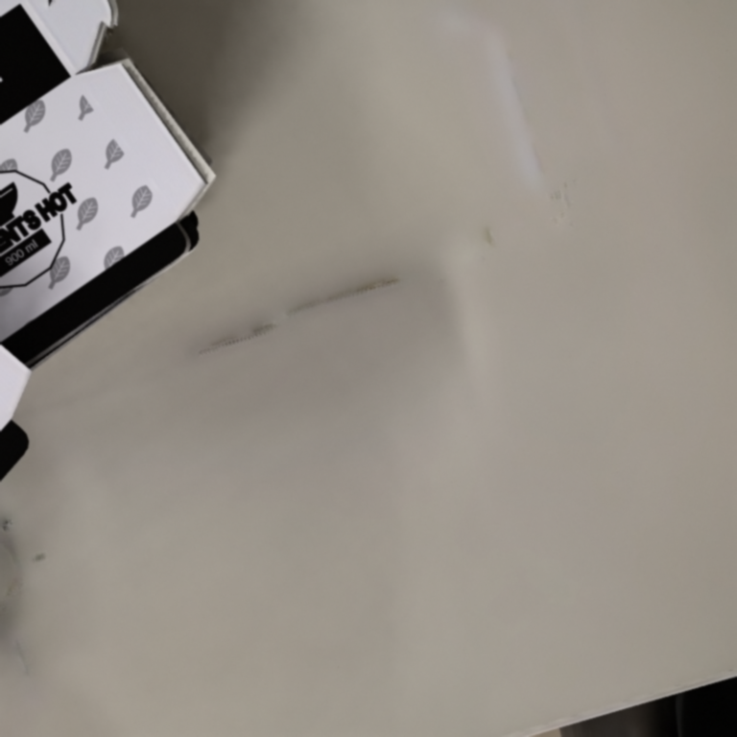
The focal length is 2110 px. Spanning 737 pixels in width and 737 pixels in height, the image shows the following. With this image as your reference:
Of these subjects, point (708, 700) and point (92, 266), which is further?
point (708, 700)

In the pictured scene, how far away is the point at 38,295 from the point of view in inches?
48.20

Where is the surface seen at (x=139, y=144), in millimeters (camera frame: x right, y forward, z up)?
(-133, 1232, 131)

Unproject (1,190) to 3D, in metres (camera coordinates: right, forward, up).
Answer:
(-0.213, 1.226, 0.103)

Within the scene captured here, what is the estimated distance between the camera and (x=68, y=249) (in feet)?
4.025

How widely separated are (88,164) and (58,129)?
1.07 inches

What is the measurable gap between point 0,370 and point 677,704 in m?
0.687

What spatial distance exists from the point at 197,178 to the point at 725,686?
0.733m

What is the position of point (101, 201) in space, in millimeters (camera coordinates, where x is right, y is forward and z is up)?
(-155, 1229, 97)

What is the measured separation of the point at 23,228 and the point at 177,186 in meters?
0.092

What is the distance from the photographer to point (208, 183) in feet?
4.063

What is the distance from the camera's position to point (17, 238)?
122.6 centimetres

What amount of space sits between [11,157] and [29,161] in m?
0.011

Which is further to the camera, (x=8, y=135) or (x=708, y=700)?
(x=708, y=700)

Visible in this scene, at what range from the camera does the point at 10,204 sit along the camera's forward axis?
4.023ft

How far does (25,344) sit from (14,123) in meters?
0.129

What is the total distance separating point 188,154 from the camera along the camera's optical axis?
1239 millimetres

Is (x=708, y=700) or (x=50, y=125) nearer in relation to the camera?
(x=50, y=125)

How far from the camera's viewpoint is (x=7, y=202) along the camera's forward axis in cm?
122.6

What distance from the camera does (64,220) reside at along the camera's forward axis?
122.8 cm

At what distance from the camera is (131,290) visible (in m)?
1.229
